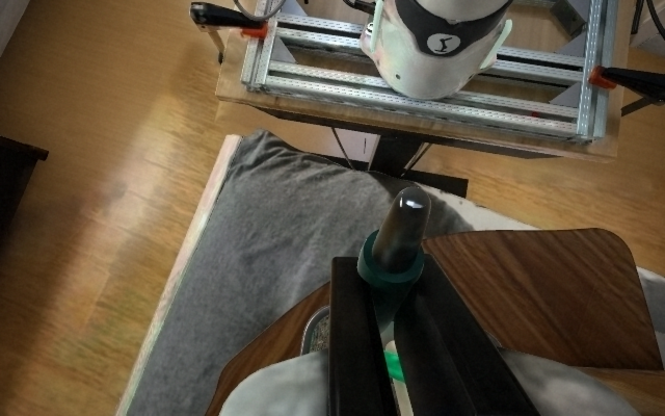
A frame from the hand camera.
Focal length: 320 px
Operator: what is distance of the spot at pixel <487, 390> to the camera
Robot: Depth: 0.03 m.
Operator: What's the depth to the spot at pixel <10, 48>?
Robot: 1.35 m.
Operator: Is the spot at pixel <10, 263> further away from the camera than the spot at pixel <167, 304>? Reply YES or NO.
Robot: YES
Operator: For this image, determine the depth of the spot at pixel <177, 103>.
Robot: It's about 1.30 m away.
Operator: Where along the depth axis is the spot at pixel <144, 52>, counting from the camera?
Robot: About 1.33 m.
Operator: How much distance separates the camera from the spot at pixel <160, 65>?
Robot: It's about 1.33 m away.
Operator: Roughly how far is the spot at pixel <487, 390> from the spot at pixel <144, 52> in the actual scene?
Robot: Approximately 1.66 m.
